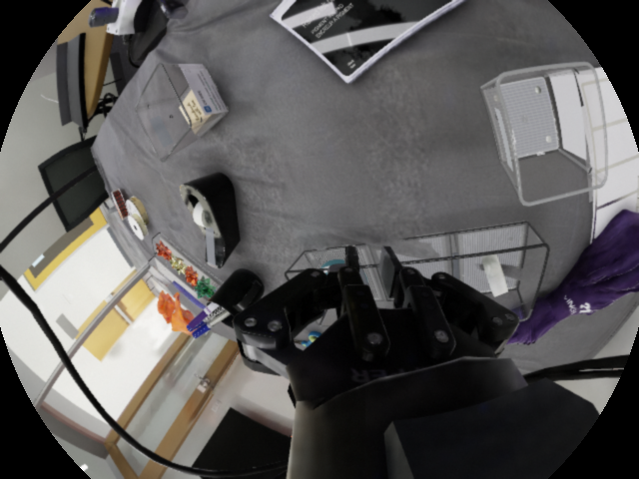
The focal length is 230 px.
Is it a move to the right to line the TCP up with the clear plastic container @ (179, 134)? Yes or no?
no
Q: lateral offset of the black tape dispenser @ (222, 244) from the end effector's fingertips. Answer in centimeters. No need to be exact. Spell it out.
twenty-one centimetres left
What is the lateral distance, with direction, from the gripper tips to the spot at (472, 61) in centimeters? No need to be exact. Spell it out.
ten centimetres right
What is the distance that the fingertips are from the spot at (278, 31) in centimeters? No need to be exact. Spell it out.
twenty-six centimetres
